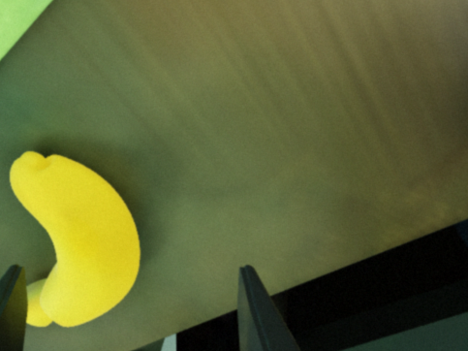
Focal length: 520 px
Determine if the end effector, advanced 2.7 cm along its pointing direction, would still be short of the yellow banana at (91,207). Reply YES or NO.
NO.
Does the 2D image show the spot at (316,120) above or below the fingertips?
Above.
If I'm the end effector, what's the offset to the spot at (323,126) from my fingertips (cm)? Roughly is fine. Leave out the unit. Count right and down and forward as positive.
5, -3, 3
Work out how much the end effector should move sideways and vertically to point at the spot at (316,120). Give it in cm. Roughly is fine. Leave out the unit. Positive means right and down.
5, -3
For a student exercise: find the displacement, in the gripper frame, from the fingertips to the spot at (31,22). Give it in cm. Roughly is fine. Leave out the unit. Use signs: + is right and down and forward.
-2, -6, 1
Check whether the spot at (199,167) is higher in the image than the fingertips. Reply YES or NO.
YES.
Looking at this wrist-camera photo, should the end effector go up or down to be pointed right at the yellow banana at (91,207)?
up
